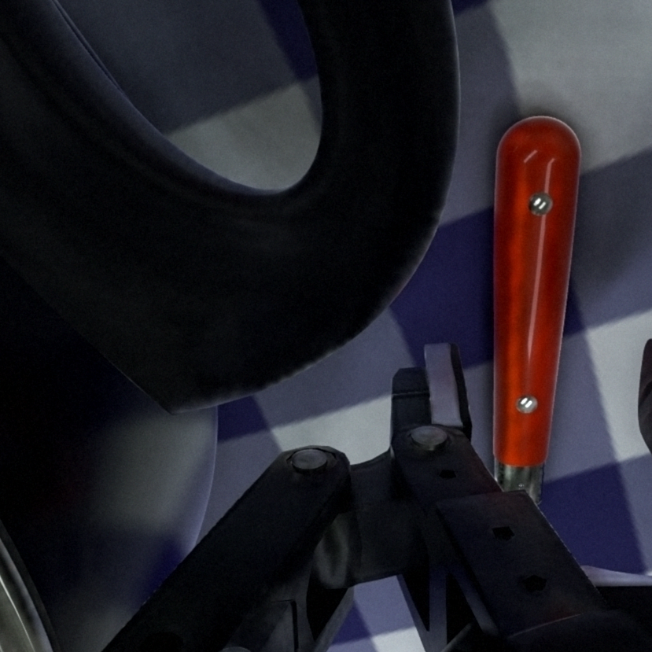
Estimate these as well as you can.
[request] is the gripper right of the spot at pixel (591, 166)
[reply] No
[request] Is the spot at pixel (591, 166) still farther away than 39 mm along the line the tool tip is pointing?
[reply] No
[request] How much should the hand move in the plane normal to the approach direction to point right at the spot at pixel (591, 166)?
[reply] Right: 12 mm, up: 39 mm
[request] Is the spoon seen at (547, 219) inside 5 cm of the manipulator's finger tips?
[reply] Yes
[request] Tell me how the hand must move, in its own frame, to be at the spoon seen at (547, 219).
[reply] Right: 1 mm, up: 30 mm, forward: 16 mm
